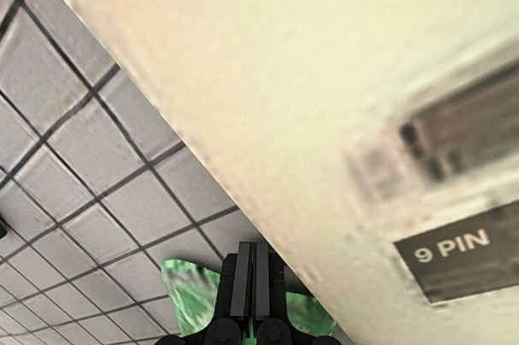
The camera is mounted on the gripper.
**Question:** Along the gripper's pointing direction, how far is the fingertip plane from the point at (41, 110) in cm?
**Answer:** 5 centimetres

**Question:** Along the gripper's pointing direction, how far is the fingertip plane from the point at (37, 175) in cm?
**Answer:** 5 centimetres

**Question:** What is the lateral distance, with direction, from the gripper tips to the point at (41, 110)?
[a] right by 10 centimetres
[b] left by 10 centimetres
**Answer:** [b] left by 10 centimetres

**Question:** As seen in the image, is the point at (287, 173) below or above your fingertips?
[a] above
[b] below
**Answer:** [a] above

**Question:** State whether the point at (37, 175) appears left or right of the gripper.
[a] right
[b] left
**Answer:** [b] left

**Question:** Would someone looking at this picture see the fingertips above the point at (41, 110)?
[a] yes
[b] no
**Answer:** [b] no

